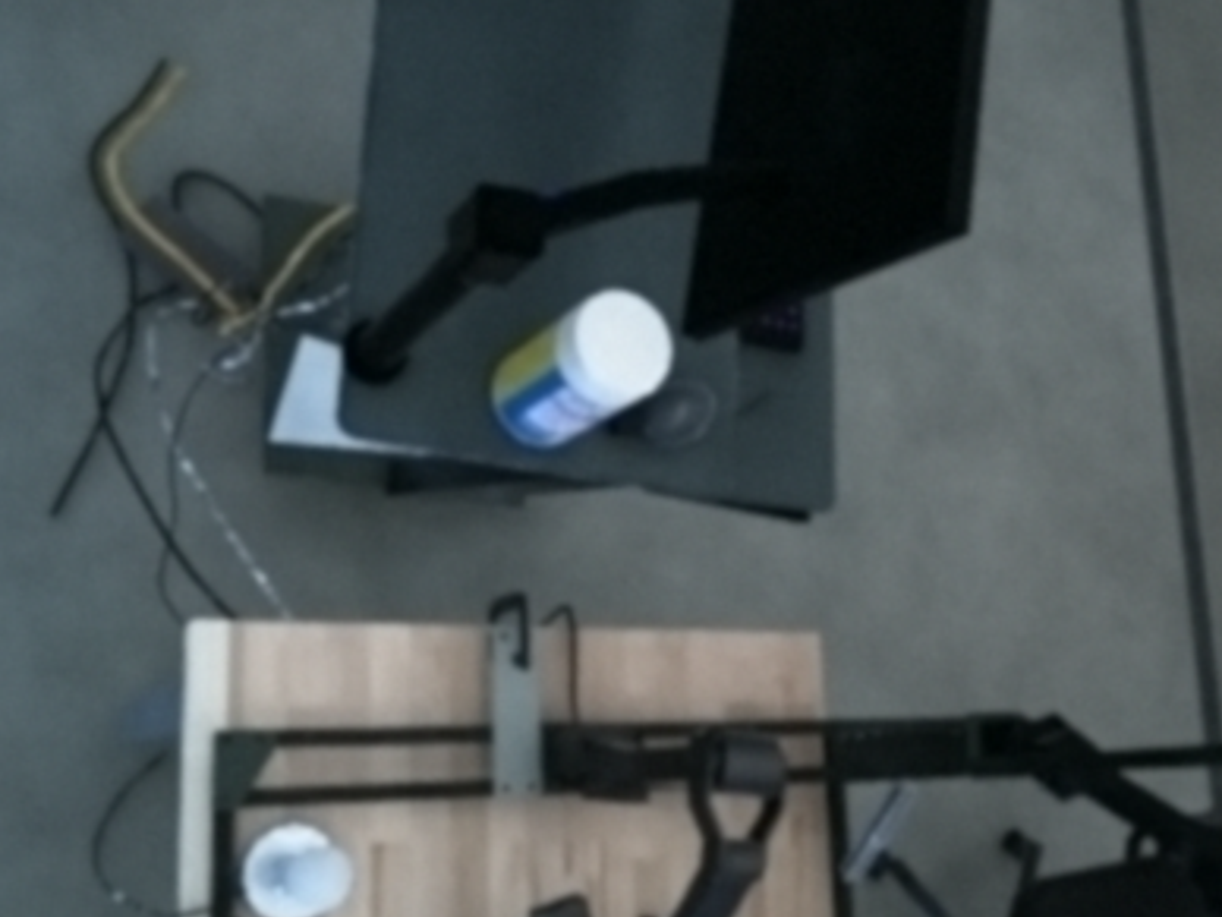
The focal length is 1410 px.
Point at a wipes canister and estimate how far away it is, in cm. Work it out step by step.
Position in the image: (590, 354)
Edges: (555, 325), (607, 414)
Span in pixels = √((607 - 555)² + (414 - 325)²) = 103 px
Real span ≈ 10.0 cm
Depth = focal length · real span / span in pixels = 1410 · 10.0 / 103 = 136.9 cm
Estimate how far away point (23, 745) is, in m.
2.024
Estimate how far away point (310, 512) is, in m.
2.290
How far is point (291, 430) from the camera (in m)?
2.221
